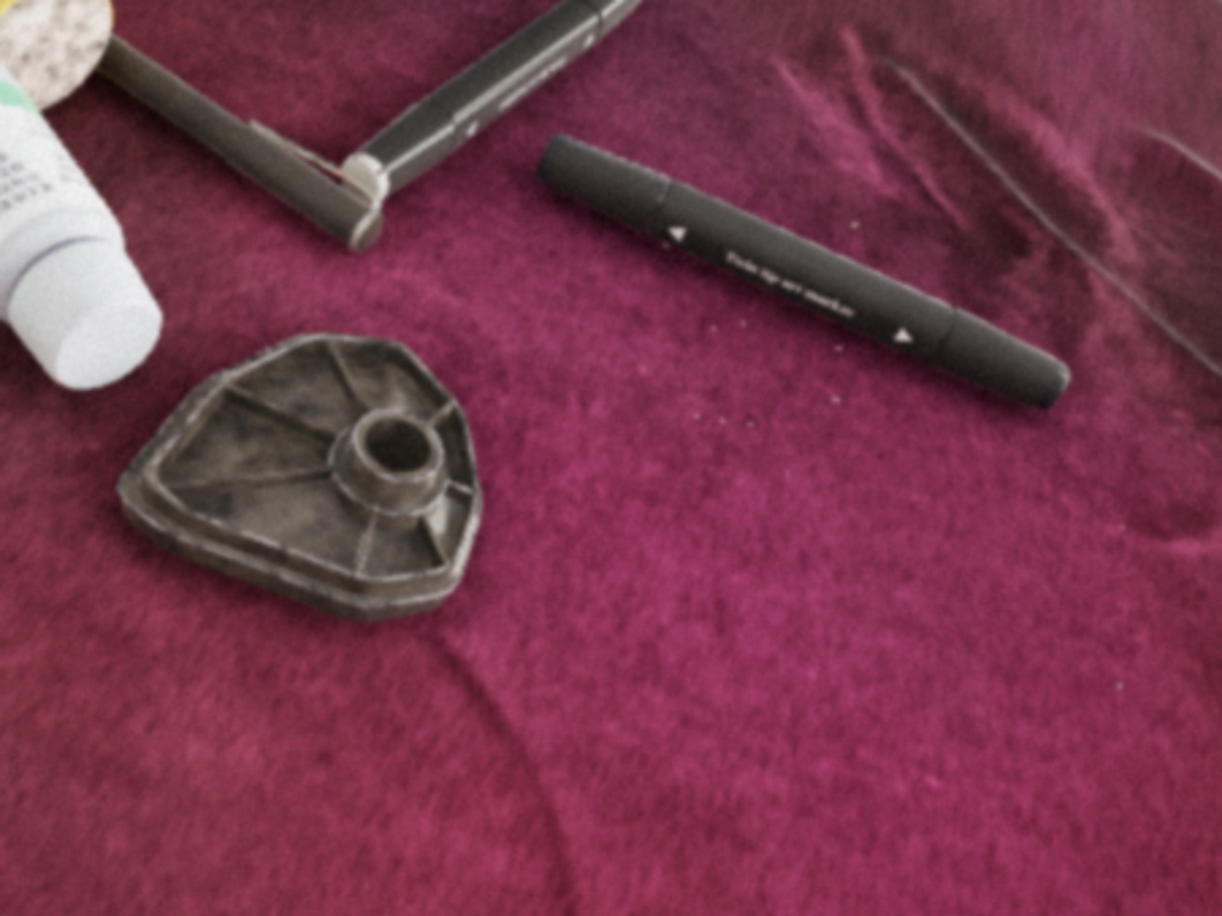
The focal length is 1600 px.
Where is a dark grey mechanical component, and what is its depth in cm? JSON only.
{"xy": [318, 483], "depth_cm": 32.3}
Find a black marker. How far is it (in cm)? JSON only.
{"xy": [730, 250], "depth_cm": 41.4}
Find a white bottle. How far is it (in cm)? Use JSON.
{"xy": [9, 204], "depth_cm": 32.7}
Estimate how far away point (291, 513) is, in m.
0.320
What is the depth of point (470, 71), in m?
0.425
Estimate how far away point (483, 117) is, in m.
0.423
